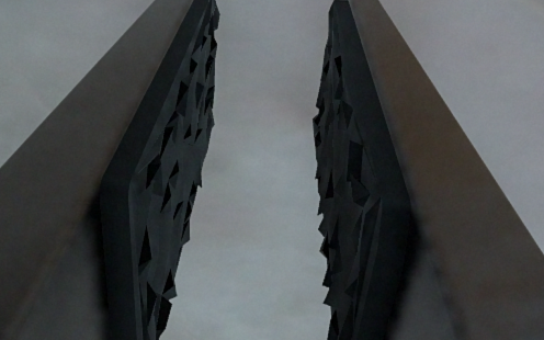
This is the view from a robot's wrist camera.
depth of point (87, 12)
[centimetres] Roughly is fine. Say it as you would aloud. thirteen centimetres
What's the z-distance of point (517, 13) from the camera (centimetres)? Roughly is fine. Say it as you would aloud. thirteen centimetres
Could you tell me how far apart point (499, 126) and point (294, 161) really are (centimetres)? Roughly is fine. Say it as you would aloud. five centimetres
